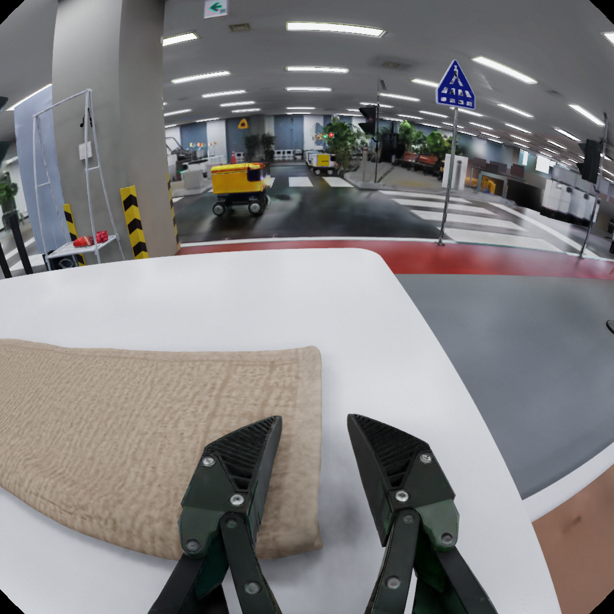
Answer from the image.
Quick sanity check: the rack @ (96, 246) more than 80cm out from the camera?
yes
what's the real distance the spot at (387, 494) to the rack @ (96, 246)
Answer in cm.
206.3cm
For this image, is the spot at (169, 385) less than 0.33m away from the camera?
yes
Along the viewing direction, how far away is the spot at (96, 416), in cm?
16.4cm
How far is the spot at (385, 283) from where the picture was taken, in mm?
356mm
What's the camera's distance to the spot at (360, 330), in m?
0.274m
